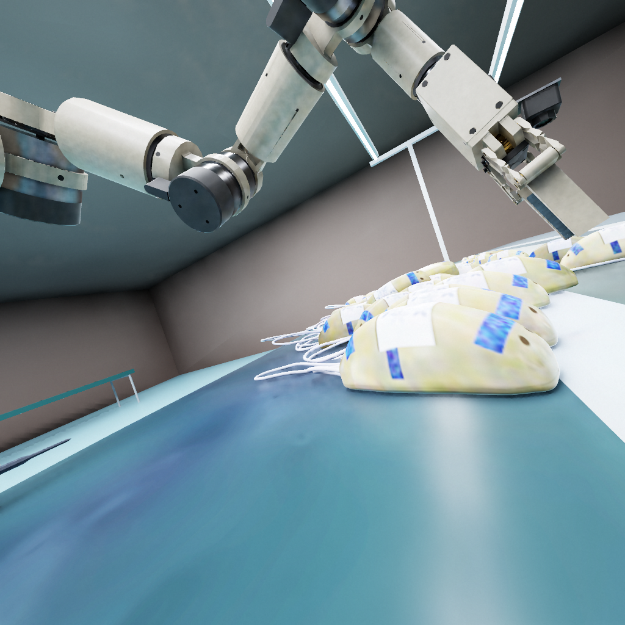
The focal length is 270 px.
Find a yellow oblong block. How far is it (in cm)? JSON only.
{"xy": [470, 346], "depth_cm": 9.4}
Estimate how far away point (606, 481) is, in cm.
5.1
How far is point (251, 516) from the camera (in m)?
0.074
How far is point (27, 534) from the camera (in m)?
0.108
